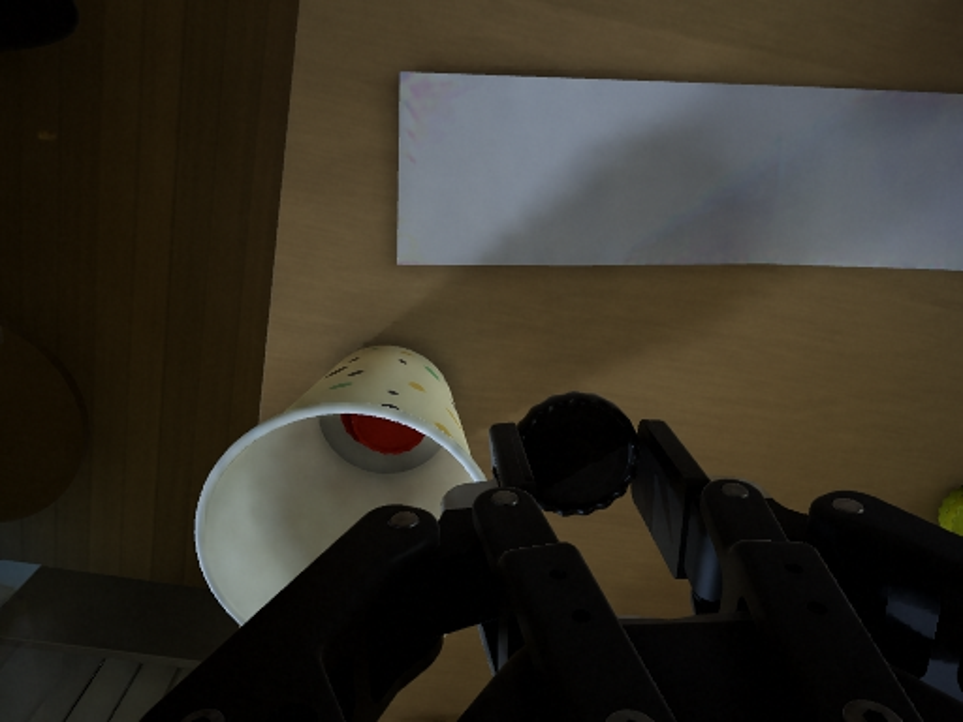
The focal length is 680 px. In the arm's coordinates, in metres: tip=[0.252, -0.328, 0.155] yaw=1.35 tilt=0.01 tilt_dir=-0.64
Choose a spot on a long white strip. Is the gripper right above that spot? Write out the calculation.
Long white strip: at (465, 141)
Where the gripper would land: (519, 318)
Gap right in the image ≈ -0.023 m
Gap up in the image ≈ 0.075 m
Image right, in the arm's axes = (cos(yaw), sin(yaw)) = (cos(1.35), sin(1.35)) = (0.219, 0.976)
Image up, in the arm's axes = (-sin(yaw), cos(yaw)) = (-0.976, 0.219)
Move = gap right · image right + gap up · image up = -0.023 · (0.219, 0.976) + 0.075 · (-0.976, 0.219) = (-0.078, -0.006) m
New position = tip + move = (0.252, -0.328) + (-0.078, -0.006) = (0.174, -0.334) m
Length of the move = √((-0.078)² + (-0.006)²) = 0.078 m
Lined up (within 0.02 m)? 0.078 ≥ 0.02, so no
